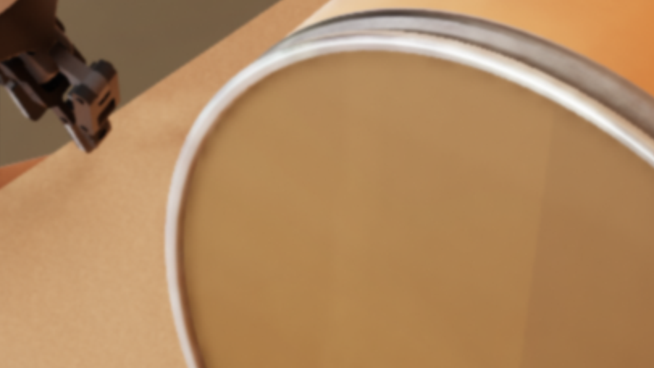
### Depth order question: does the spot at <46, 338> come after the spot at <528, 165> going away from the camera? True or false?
true

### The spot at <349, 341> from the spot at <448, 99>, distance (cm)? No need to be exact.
roughly 17 centimetres

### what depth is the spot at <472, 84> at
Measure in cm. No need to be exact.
roughly 160 centimetres

